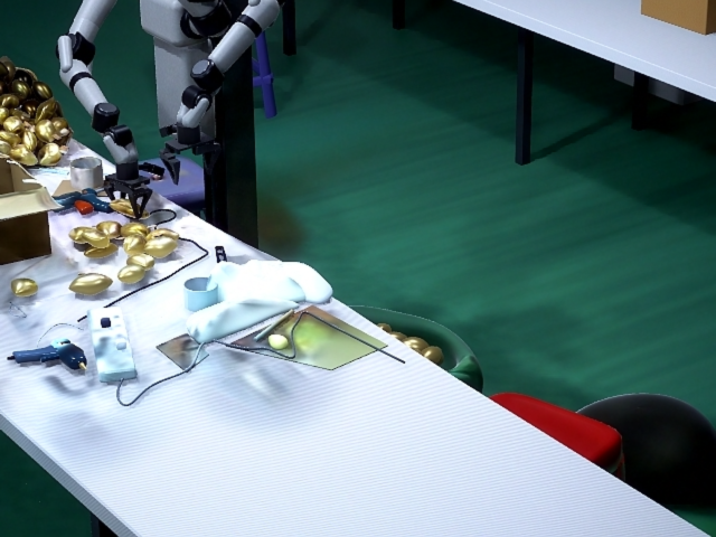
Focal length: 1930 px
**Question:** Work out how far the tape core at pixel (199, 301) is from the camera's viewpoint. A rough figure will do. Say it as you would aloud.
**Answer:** fourteen feet

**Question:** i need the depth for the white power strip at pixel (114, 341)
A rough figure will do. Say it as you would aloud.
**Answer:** fourteen feet

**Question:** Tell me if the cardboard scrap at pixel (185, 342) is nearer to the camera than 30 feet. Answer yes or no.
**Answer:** yes

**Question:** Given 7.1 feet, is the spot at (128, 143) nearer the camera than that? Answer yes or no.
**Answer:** no

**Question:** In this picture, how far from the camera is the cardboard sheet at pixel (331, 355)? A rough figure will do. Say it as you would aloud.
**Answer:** fourteen feet

